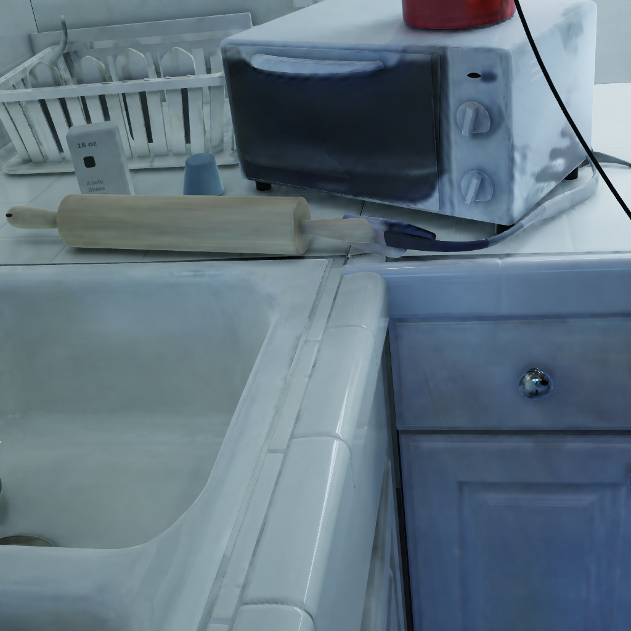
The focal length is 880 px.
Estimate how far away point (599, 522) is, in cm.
99.9
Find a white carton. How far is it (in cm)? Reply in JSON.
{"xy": [92, 174], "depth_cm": 107.0}
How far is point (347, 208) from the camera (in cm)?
101.9
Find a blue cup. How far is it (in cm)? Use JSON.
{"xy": [209, 175], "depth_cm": 108.3}
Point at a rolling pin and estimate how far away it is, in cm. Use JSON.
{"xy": [268, 219], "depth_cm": 89.1}
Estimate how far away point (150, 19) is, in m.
1.42
